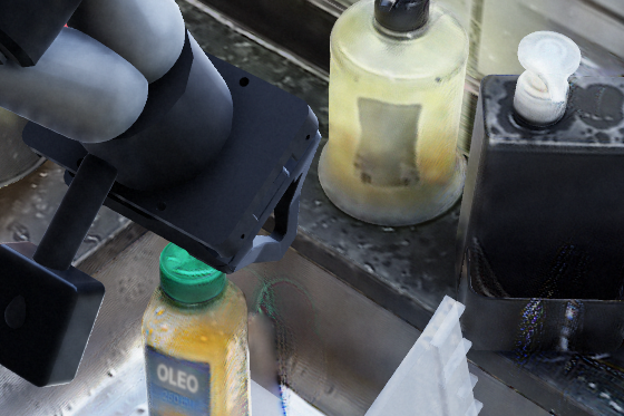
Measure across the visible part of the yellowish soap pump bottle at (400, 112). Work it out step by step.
Real size ≈ 7.5 cm
Opposite edges: (328, 110), (460, 114)
Size in the image = sqrt((460 - 328)^2 + (114 - 110)^2) = 132 px
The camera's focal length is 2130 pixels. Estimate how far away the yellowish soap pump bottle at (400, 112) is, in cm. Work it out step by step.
Depth = focal length * real size / size in the image = 2130 * 7.5 / 132 = 121.0 cm
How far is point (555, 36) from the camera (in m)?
1.09
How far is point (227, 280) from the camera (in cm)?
121.5
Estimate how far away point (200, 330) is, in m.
1.19
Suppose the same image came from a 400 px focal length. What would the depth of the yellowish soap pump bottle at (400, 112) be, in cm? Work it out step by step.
Depth = focal length * real size / size in the image = 400 * 7.5 / 132 = 22.7 cm
